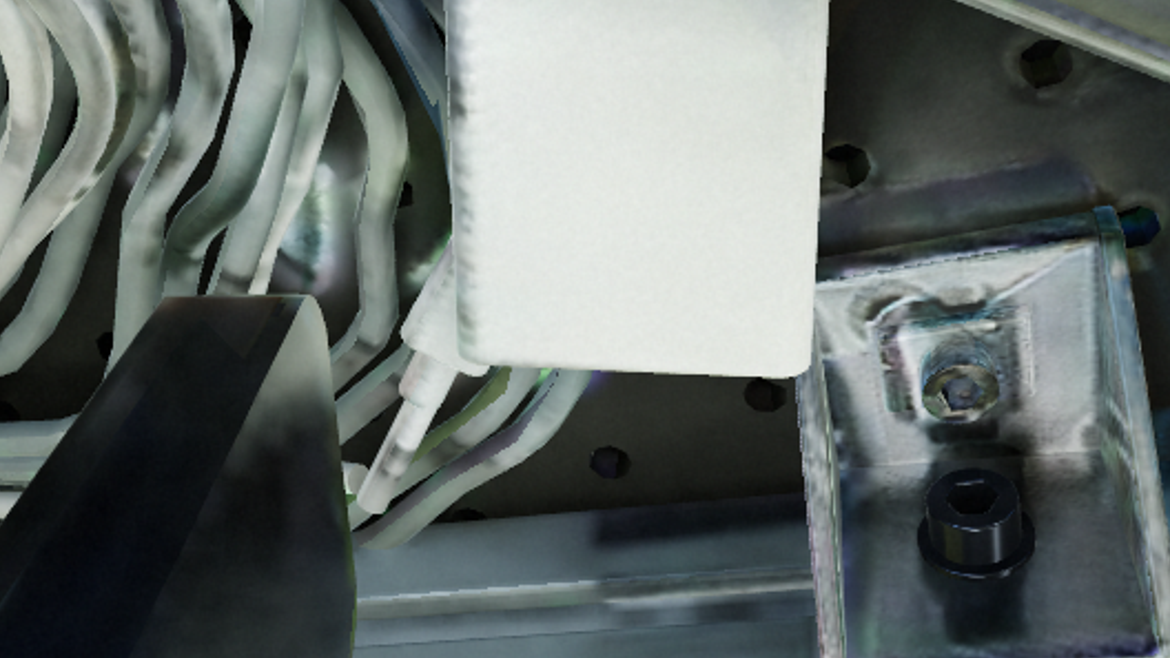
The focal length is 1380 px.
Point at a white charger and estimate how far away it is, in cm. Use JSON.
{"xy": [594, 43], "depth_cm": 13.1}
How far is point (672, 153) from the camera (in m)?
0.134
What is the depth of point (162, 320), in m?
0.062
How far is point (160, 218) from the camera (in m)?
0.164
